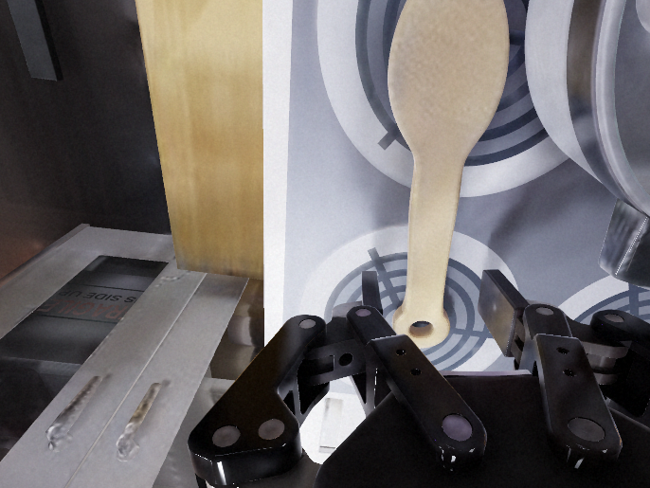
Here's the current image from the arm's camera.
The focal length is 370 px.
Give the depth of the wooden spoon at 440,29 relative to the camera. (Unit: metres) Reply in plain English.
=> The camera is 0.127 metres from the wooden spoon at 440,29.
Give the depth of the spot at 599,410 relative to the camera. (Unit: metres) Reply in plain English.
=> The camera is 0.070 metres from the spot at 599,410.
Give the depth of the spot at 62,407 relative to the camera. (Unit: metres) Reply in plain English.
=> The camera is 0.619 metres from the spot at 62,407.
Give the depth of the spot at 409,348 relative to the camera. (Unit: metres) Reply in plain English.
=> The camera is 0.094 metres from the spot at 409,348.
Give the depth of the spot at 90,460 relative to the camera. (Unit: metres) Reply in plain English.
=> The camera is 0.541 metres from the spot at 90,460.
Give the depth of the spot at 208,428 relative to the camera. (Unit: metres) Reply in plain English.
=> The camera is 0.077 metres from the spot at 208,428.
